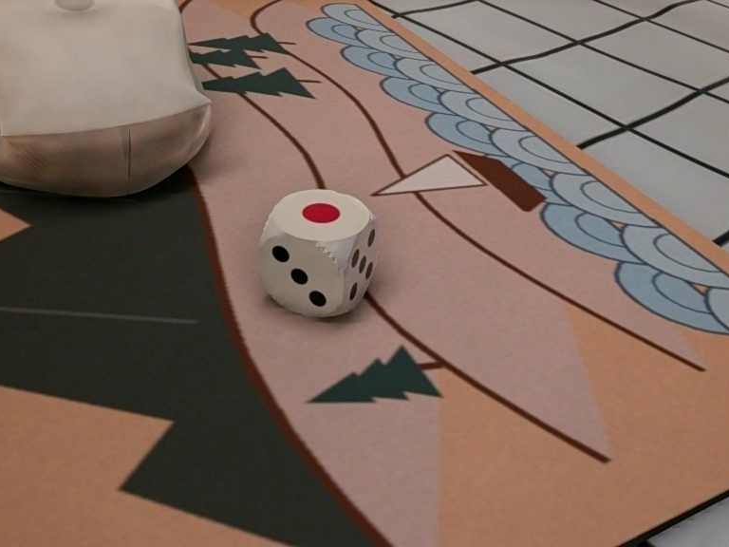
The distance between the camera and the white die @ (313,245) comes out to 15 centimetres.
The picture puts point (585,101) at a depth of 25 centimetres.
Of point (27,115) and point (368,368), the more distant from the viewpoint is point (27,115).
Looking through the camera, point (696,235) is about 19 centimetres away.
Measured from the camera, point (393,471) is 13 centimetres away.
In camera coordinates, point (40,259) has a depth of 17 centimetres.
The camera sees point (689,445) at a depth of 13 centimetres.
The white die @ (313,245) and point (27,115) sit about 7 centimetres from each other.
